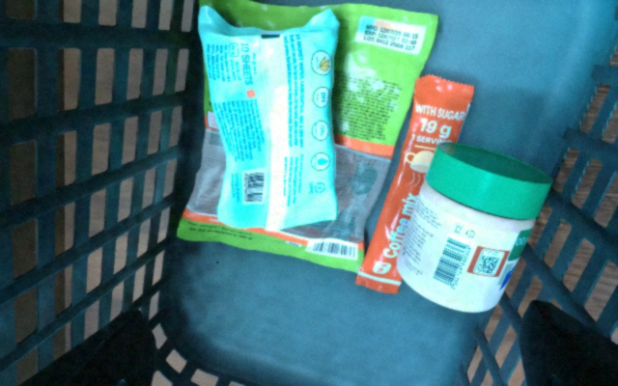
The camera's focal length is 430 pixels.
depth reading for the jar at (x=445, y=261): 23.9 cm
point (x=26, y=227) distance from lens: 34.4 cm
point (x=301, y=127) depth: 25.1 cm
